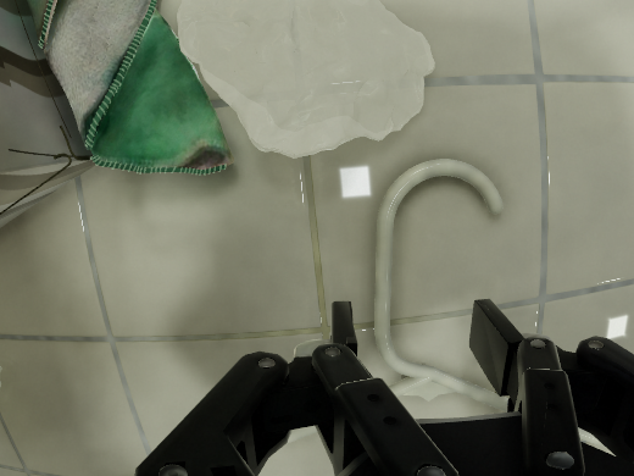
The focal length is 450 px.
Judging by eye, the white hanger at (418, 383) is 213 millimeters from the camera.
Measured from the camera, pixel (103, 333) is 215 millimeters away.
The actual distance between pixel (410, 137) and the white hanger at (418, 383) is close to 120 millimeters.
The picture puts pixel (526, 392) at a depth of 96 millimeters.
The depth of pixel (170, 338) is 215 millimeters.
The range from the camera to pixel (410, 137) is 190 millimeters.
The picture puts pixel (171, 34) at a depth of 178 millimeters.
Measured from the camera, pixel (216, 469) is 79 millimeters away.
